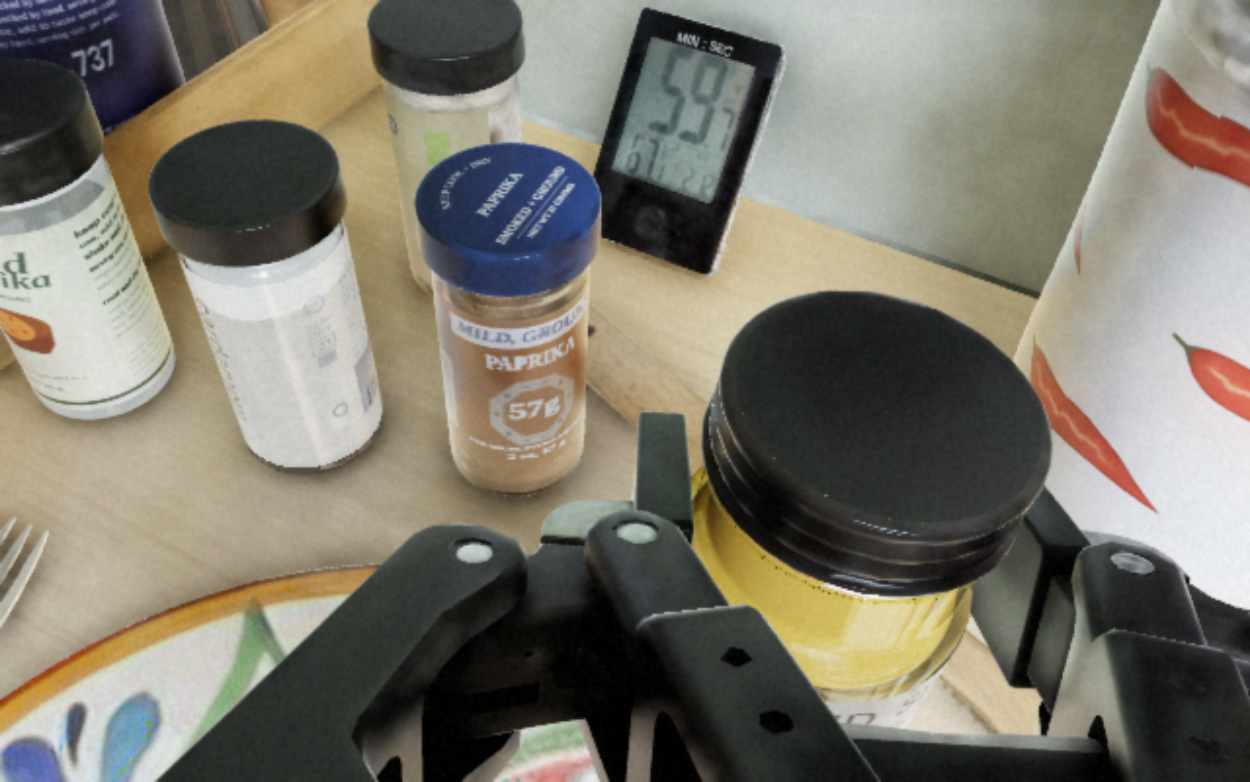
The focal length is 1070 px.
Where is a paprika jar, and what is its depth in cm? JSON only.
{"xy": [487, 350], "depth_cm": 29.8}
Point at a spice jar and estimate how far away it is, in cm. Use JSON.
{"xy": [69, 237], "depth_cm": 31.3}
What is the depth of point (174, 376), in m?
0.380
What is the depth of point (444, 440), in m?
0.365
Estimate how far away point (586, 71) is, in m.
0.470
